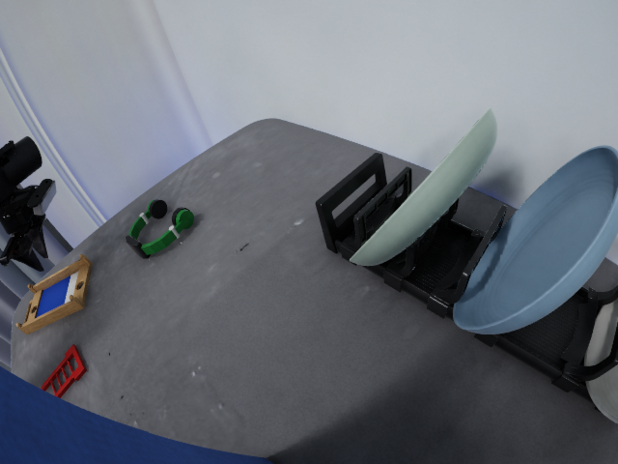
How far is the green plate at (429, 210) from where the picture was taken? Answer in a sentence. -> The camera is 19.0 centimeters from the green plate at (429, 210).
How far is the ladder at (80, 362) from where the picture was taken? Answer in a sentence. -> The camera is 31.2 centimeters from the ladder at (80, 362).
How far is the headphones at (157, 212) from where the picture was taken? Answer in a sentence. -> The camera is 49.2 centimeters from the headphones at (157, 212).
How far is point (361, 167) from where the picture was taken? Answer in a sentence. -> The camera is 34.3 centimeters from point (361, 167).
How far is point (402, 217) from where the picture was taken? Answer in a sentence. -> The camera is 19.4 centimeters from point (402, 217).
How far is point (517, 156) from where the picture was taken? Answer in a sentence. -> The camera is 30.5 centimeters from point (517, 156).
